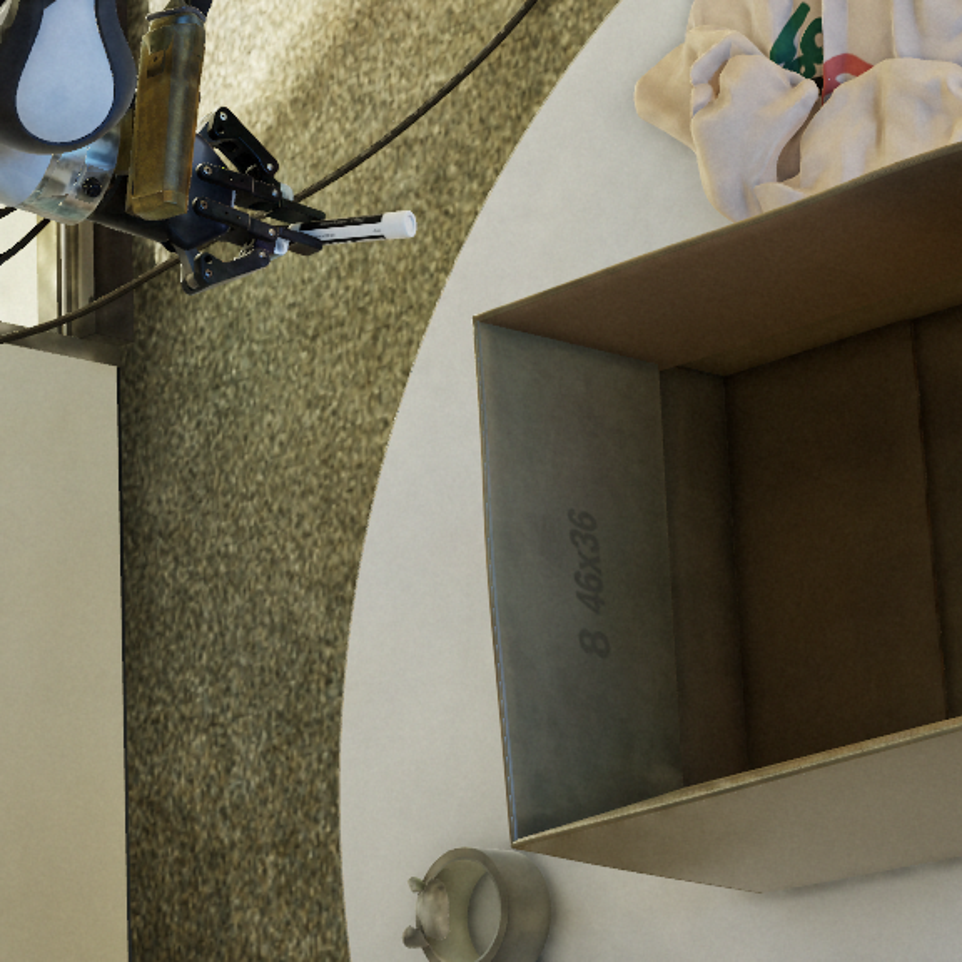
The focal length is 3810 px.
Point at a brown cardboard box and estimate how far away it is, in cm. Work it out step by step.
Location: (822, 506)
Edge pixels: (860, 175), (921, 863)
Size in pixels = √((921 − 860)² + (863 − 175)²) = 691 px
True size ≈ 46.3 cm
Depth = focal length × true size / size in pixels = 3810 × 46.3 / 691 = 255.3 cm
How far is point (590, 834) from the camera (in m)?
2.432
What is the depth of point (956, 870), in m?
2.547
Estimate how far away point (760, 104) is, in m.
2.693
